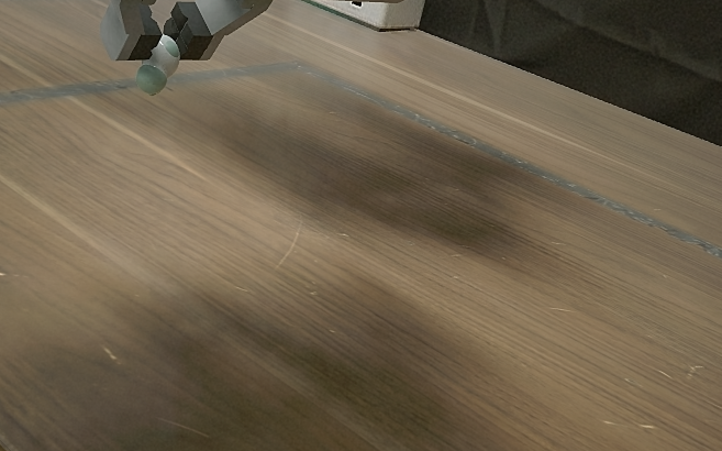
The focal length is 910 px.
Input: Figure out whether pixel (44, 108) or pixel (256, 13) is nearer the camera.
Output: pixel (256, 13)
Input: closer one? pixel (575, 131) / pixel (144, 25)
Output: pixel (144, 25)
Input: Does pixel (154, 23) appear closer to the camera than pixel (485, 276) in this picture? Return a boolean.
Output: true
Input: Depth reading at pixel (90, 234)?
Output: 457 mm
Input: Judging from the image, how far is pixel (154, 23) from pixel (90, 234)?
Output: 150 mm
